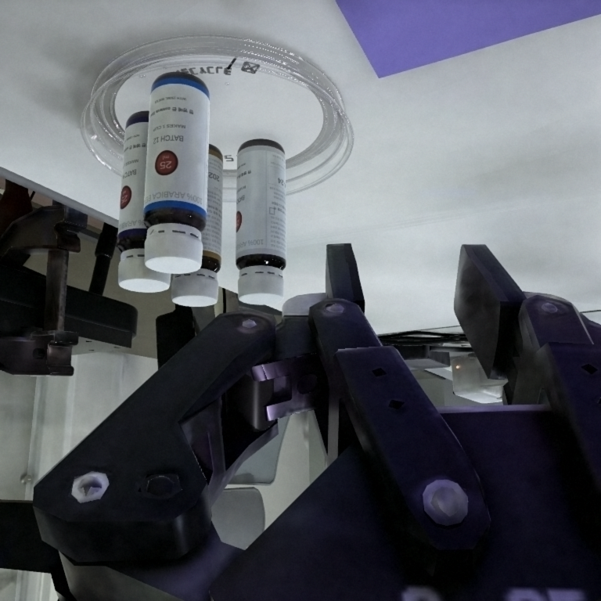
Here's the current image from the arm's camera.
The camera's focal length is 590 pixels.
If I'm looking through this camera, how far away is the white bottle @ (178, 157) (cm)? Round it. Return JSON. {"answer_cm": 22}
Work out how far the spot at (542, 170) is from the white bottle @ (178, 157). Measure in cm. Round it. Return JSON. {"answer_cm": 21}
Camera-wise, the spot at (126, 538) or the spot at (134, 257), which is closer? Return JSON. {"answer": "spot at (126, 538)"}
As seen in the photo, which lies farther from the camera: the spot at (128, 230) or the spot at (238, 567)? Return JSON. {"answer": "spot at (128, 230)"}
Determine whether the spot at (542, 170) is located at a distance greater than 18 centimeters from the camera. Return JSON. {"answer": true}
